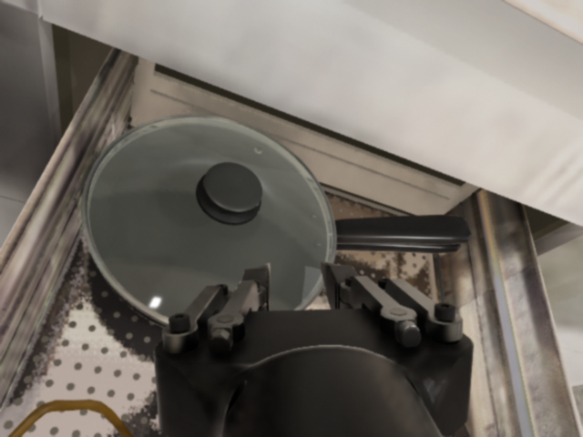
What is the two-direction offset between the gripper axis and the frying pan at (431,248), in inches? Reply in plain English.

The alignment correction needed for the frying pan at (431,248) in the tool frame is 6.1 in right and 1.6 in down.

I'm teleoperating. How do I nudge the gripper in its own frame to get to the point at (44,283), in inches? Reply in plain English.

In the end effector's frame, the offset from the fingertips to the point at (44,283) is 7.1 in left, 1.2 in down and 2.6 in forward.

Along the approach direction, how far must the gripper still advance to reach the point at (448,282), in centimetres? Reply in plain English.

Only counting the approach direction, the point at (448,282) is forward of the fingertip plane by 23.0 cm.

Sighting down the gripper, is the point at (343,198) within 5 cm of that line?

no

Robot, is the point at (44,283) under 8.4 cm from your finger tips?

no

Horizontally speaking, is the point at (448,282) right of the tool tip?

yes

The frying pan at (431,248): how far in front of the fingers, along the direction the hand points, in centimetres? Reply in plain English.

Counting only the direction the gripper points, the frying pan at (431,248) is ahead of the jaw tips by 19.3 cm.

